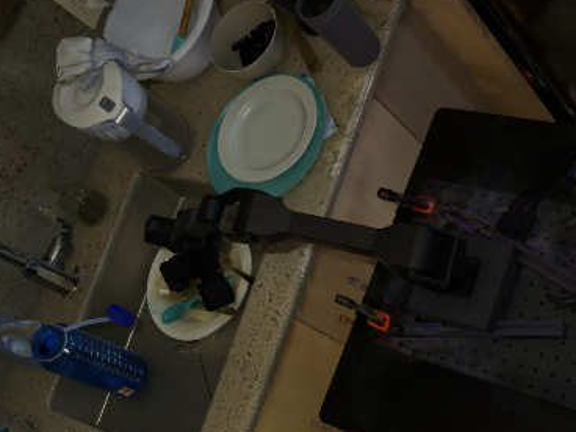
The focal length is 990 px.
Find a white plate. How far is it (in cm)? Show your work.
Position in the image: (280, 127)
Endpoints: (225, 170), (308, 87)
Span in the image = sqrt((308 - 225)^2 + (170 - 87)^2) = 117 px
True span ≈ 22.2 cm
Distance = focal length * true span / span in the image = 990 * 22.2 / 117 = 187.8 cm
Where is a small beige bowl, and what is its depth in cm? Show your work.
Position in the image: (224, 30)
Endpoints: (220, 70), (276, 14)
Span in the image = sqrt((276 - 220)^2 + (70 - 14)^2) = 79 px
True span ≈ 15.4 cm
Distance = focal length * true span / span in the image = 990 * 15.4 / 79 = 193.0 cm
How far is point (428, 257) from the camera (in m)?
1.462
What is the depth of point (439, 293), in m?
1.572
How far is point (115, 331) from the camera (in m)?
2.100
